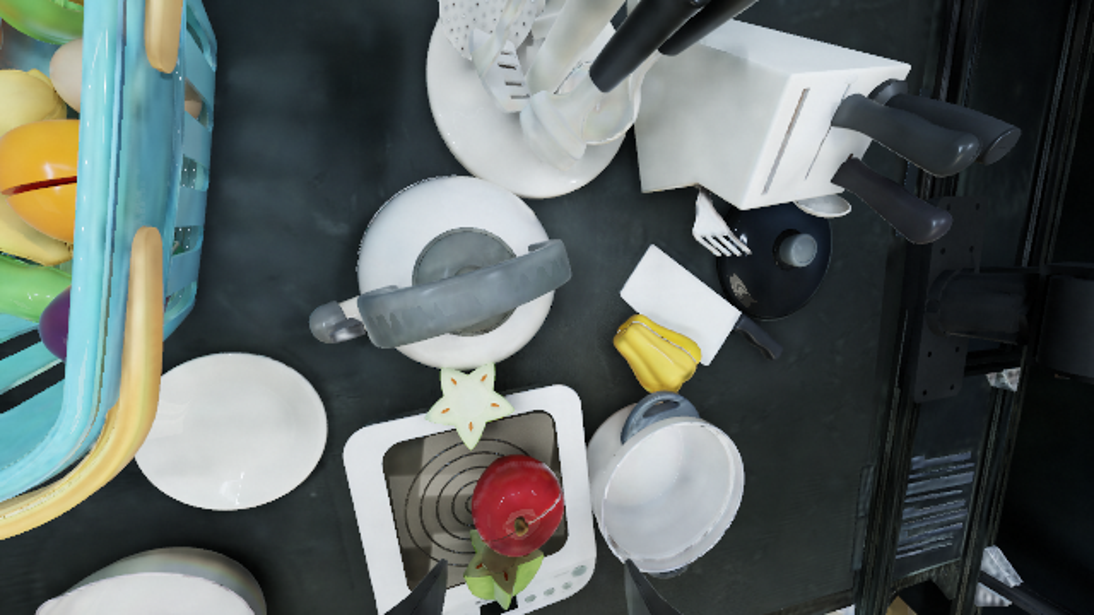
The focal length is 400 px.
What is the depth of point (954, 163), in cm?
15.0
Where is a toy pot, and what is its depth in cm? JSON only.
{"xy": [672, 508], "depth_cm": 33.8}
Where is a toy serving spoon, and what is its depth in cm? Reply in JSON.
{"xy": [556, 122], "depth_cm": 20.7}
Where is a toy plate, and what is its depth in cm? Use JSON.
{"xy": [192, 455], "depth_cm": 24.4}
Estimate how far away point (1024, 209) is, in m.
0.433
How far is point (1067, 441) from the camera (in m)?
0.459
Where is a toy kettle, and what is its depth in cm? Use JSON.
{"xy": [441, 308], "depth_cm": 15.7}
